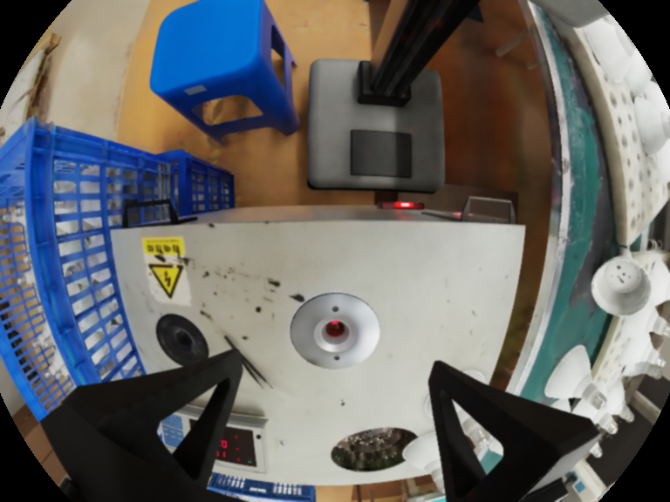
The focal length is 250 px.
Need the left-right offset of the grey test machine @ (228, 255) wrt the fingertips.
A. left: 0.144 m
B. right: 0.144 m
A.

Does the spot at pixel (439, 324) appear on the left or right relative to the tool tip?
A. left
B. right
B.

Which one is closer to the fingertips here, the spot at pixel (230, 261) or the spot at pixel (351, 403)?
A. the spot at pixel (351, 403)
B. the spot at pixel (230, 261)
B.

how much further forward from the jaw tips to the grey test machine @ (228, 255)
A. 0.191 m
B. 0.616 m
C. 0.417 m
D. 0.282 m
A.

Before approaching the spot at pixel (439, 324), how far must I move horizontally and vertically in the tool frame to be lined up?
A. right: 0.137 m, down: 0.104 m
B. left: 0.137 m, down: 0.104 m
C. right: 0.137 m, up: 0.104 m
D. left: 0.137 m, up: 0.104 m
A.

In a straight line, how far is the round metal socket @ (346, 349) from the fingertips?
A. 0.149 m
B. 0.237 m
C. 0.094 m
B.

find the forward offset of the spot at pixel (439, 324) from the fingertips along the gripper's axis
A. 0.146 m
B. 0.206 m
B.

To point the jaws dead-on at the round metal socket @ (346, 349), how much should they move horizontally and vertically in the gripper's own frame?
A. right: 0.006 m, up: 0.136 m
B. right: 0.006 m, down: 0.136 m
B.

